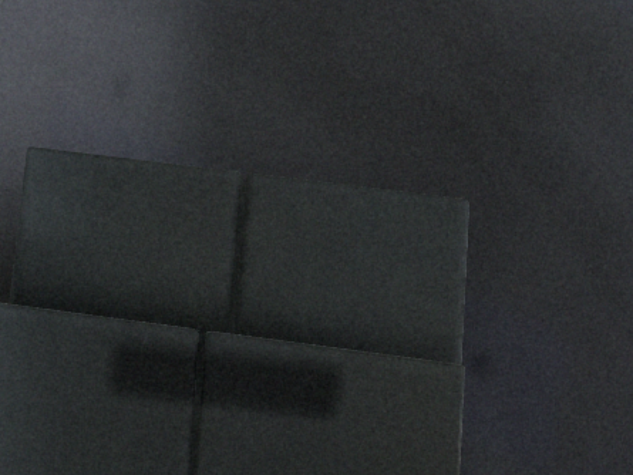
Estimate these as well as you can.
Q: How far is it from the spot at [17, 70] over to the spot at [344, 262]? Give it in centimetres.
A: 8.8
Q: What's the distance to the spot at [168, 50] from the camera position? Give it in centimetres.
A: 17.3
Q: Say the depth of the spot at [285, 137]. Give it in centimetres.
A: 17.2
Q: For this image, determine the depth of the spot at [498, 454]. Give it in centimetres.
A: 16.9
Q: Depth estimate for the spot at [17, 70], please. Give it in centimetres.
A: 17.2
